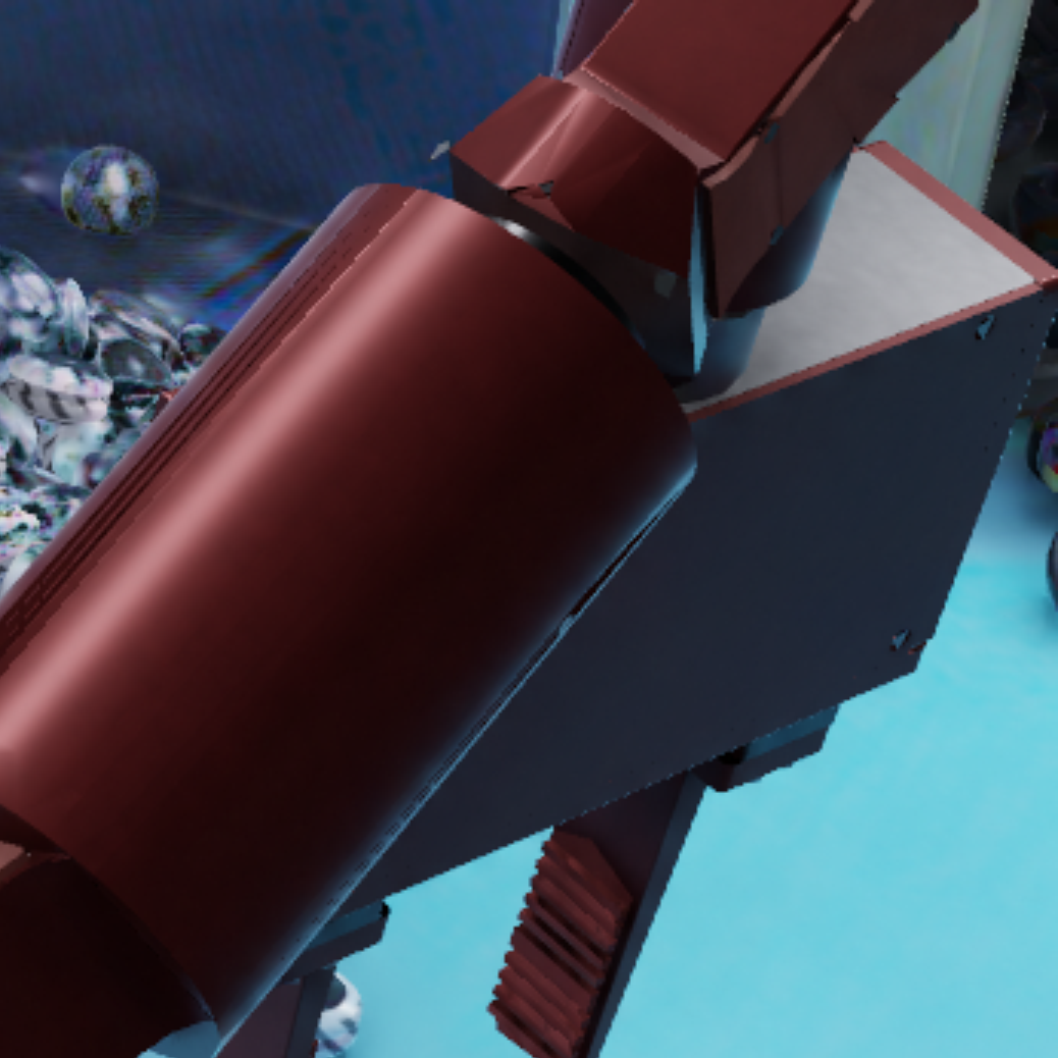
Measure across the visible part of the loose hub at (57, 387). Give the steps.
True size ≈ 1.9 cm
Edge pixels: (15, 377), (100, 399)
Size in the image = √((100 - 15)² + (399 - 377)²) = 88 px
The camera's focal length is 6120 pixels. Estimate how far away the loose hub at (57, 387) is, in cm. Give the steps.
Distance = focal length · true size / size in the image = 6120 · 1.9 / 88 = 132.1 cm
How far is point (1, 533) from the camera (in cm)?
126.1
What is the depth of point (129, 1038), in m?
0.782
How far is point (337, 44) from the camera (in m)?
1.420
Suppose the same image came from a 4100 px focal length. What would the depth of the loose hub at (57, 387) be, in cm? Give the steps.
Distance = focal length · true size / size in the image = 4100 · 1.9 / 88 = 88.5 cm
